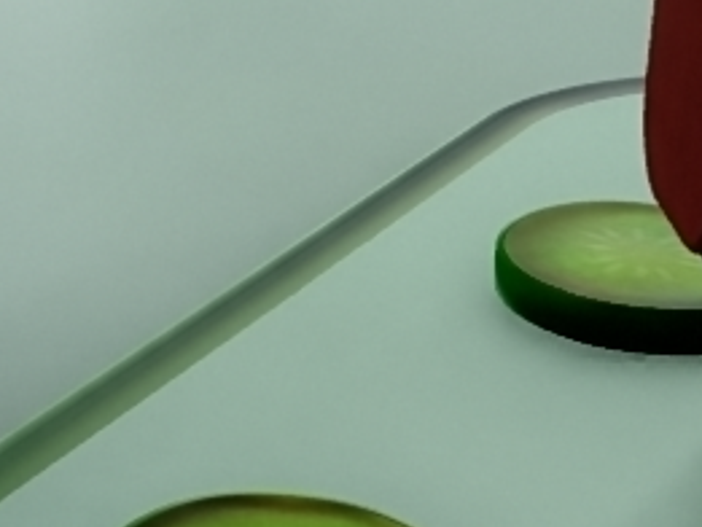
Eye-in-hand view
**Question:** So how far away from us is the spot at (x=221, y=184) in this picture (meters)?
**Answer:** ~0.255 m

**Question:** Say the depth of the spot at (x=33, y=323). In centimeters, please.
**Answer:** ~21.3 cm

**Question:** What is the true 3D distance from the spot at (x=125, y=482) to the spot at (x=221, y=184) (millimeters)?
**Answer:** ~91 mm

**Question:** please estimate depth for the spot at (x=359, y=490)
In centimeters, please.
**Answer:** ~17.0 cm

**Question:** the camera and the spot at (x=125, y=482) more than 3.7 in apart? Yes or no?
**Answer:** yes

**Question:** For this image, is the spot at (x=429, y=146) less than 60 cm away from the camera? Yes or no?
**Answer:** yes

